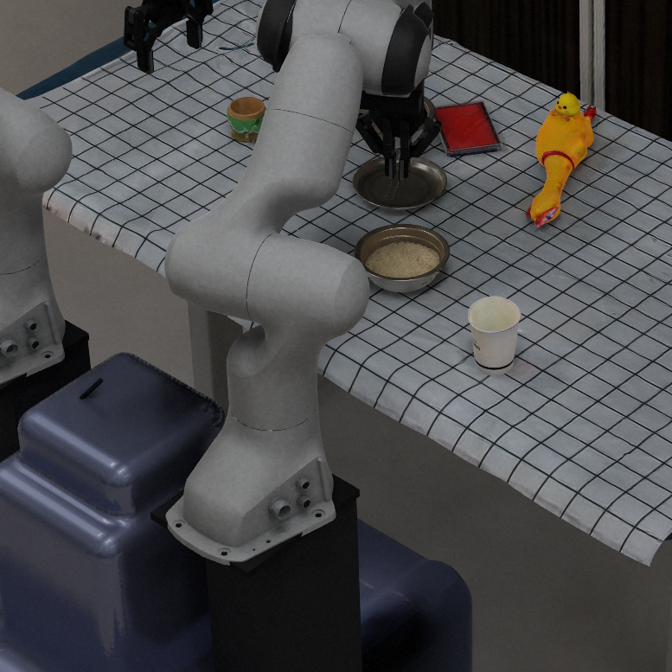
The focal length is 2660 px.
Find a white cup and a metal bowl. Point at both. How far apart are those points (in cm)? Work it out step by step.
White cup: at (498, 342), depth ≈ 352.7 cm
Metal bowl: at (406, 231), depth ≈ 377.5 cm
Offset across the image ≈ 19.5 cm
Depth offset = 377.5 - 352.7 = 24.8 cm
Straight-line distance = sqrt(offset across the image^2 + depth offset^2) = sqrt(19.5^2 + 24.8^2) = 31.5 cm
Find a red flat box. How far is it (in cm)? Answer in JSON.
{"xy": [464, 124], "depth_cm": 404.4}
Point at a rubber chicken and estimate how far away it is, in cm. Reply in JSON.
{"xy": [562, 136], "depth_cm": 393.3}
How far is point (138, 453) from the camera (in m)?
3.401
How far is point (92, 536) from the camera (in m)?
3.390
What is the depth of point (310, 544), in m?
3.361
